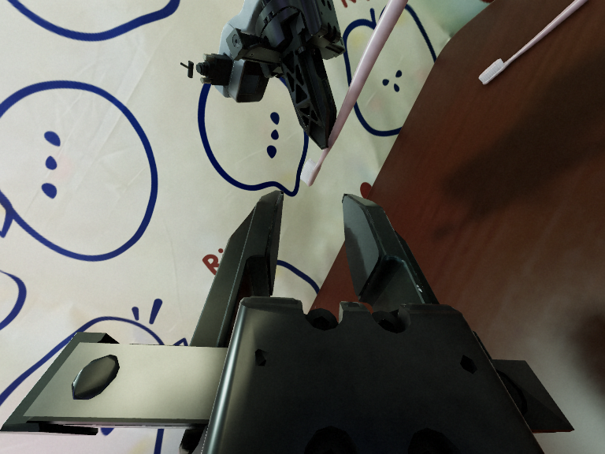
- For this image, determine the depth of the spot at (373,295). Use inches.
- In camera coordinates, the spot at (373,295) has a depth of 2.8 inches.
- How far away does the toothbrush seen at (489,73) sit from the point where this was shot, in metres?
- Seen from the camera, the toothbrush seen at (489,73) lies at a depth of 0.287 metres.
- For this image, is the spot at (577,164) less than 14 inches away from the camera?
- yep
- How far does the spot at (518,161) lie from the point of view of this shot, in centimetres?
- The depth of the spot at (518,161) is 21.2 centimetres.
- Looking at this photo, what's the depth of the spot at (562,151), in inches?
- The distance between the lens and the spot at (562,151) is 7.2 inches.
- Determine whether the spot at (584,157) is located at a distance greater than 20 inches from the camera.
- nope
